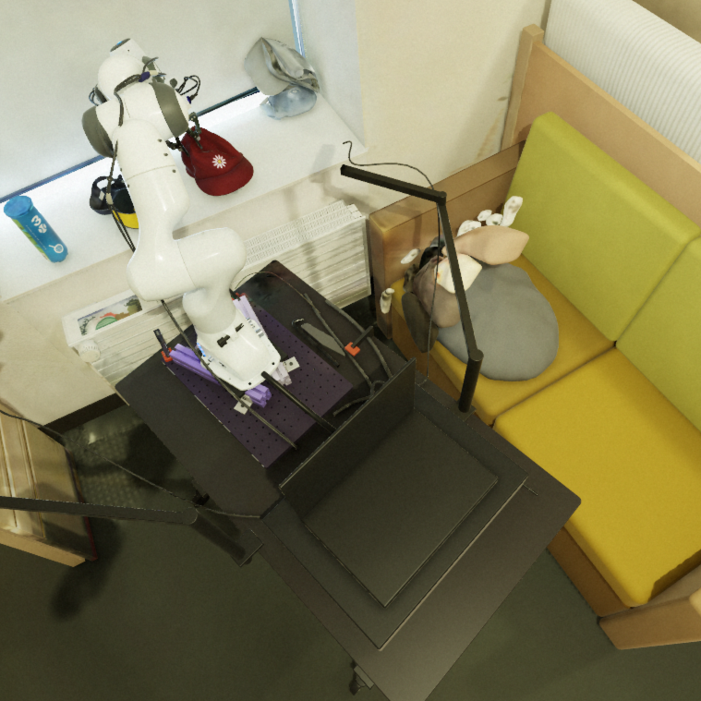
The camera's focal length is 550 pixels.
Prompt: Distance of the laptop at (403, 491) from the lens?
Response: 1.2 meters

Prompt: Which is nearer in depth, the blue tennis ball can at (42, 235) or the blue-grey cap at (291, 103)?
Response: the blue tennis ball can

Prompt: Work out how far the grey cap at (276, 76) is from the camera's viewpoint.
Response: 1.9 meters

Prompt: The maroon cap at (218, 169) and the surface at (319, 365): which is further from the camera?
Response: the maroon cap at (218, 169)

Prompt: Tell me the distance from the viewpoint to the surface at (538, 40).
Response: 1.7 meters

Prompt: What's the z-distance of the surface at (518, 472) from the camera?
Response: 1.2 meters

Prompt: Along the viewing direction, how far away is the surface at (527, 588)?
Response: 1.8 meters

